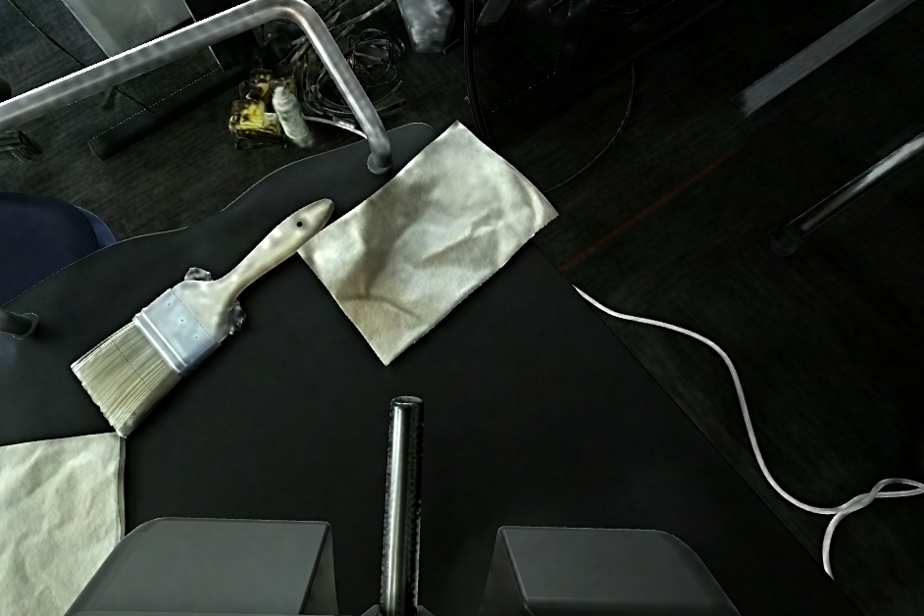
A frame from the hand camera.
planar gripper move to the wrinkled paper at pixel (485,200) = Right: 57 millimetres, up: 98 millimetres.
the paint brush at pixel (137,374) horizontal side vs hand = Left.
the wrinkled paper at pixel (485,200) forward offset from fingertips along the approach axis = 240 millimetres.
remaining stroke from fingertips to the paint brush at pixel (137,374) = 187 millimetres.
